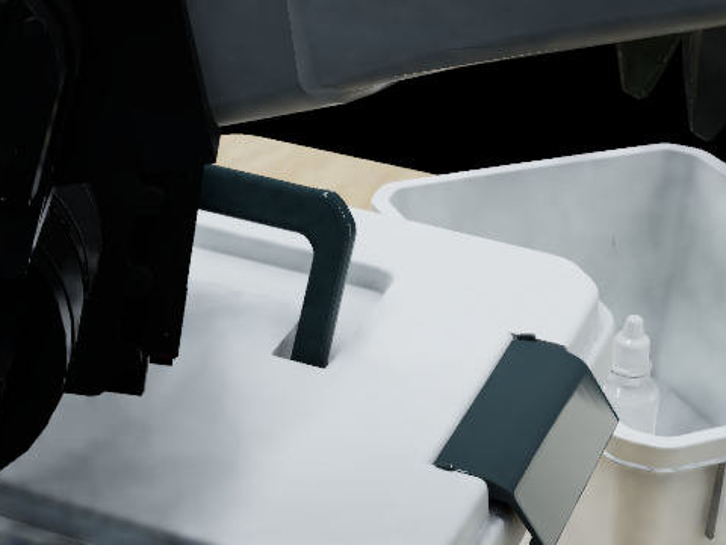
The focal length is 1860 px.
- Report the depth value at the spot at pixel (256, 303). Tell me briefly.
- Approximately 55.3cm.
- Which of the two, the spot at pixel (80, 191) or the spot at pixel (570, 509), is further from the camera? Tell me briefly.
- The spot at pixel (570, 509) is the more distant one.
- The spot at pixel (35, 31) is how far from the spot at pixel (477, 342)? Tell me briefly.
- Straight line: 26.8cm.
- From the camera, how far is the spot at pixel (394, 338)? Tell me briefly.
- Looks like 53.9cm.
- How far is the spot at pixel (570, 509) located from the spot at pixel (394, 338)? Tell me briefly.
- Best guess: 7.4cm.
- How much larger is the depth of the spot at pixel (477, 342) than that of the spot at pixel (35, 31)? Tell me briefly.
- It's 24.8cm deeper.
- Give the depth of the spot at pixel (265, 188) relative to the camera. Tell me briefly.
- 53.5cm, roughly.
